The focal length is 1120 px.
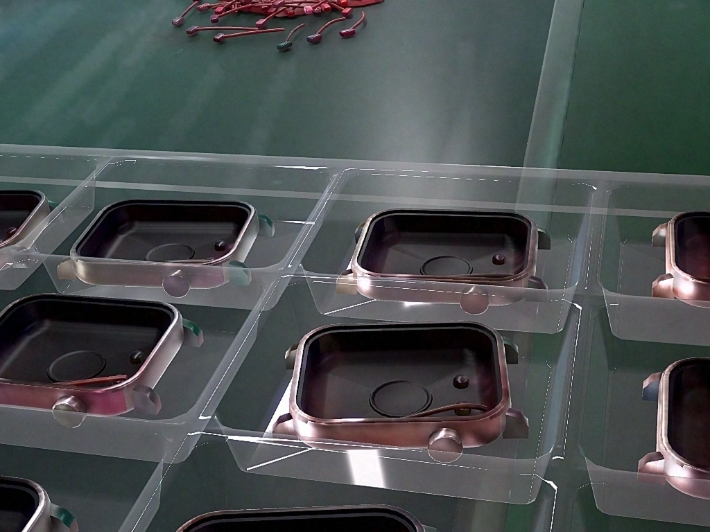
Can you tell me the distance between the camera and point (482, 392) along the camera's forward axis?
0.773 ft

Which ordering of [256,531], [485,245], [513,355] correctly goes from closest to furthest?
1. [256,531]
2. [513,355]
3. [485,245]

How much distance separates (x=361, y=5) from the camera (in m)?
0.50

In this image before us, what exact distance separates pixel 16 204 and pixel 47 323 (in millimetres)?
66

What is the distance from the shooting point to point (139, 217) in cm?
31.2

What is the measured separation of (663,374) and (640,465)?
25 mm

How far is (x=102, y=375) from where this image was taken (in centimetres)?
25.1

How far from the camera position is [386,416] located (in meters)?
0.23

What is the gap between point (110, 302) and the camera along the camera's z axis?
0.27 m

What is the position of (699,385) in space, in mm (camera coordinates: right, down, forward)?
(71, 25, 230)

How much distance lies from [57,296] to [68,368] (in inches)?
0.85

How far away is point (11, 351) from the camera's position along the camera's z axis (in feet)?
0.85

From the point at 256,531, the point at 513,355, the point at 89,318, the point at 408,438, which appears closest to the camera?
the point at 256,531

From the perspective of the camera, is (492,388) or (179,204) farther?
(179,204)

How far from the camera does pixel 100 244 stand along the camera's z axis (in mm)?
301

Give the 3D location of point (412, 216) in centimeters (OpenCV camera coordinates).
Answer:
(1.5, -1.3, 29.5)

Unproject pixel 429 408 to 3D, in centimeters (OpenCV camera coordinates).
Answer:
(1.5, 3.0, 23.3)

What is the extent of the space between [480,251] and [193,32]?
9.12 inches

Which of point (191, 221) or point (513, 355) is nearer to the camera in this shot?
point (513, 355)

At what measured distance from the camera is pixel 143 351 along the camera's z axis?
25.8cm

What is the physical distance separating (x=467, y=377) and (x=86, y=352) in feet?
0.29

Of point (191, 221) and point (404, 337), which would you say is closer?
point (404, 337)

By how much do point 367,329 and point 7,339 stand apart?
8.5 centimetres
